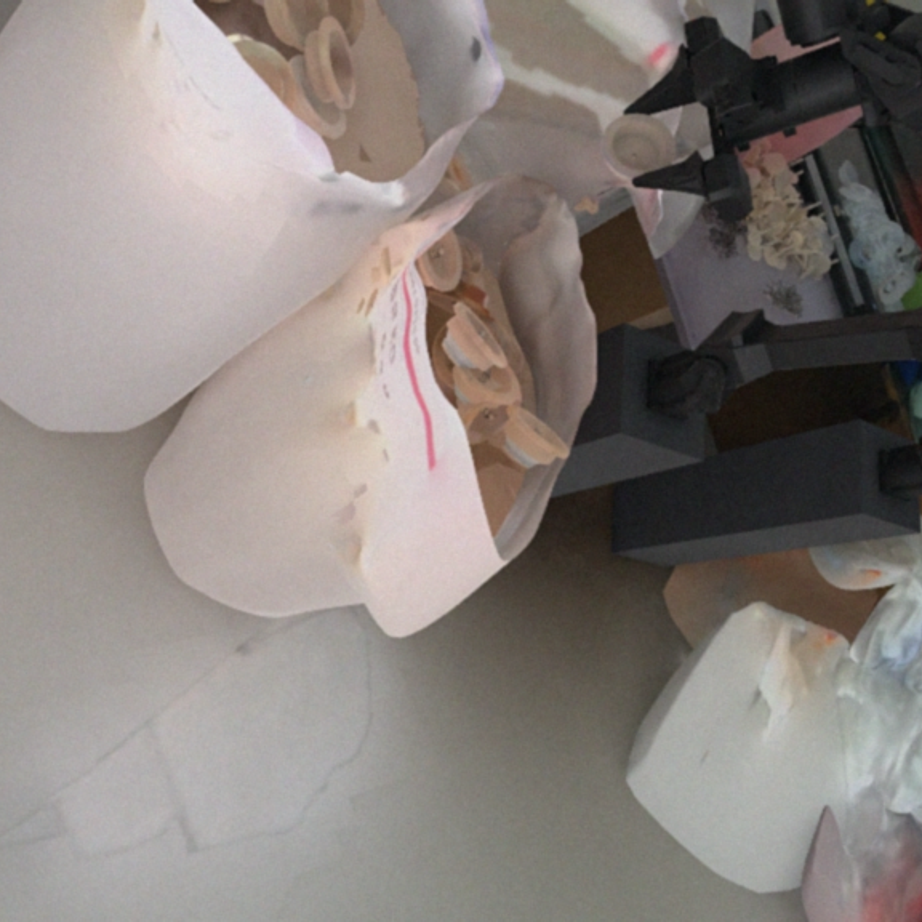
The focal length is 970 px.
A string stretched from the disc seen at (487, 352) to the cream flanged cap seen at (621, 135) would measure 253 millimetres.
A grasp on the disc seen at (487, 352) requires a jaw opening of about 63 millimetres.
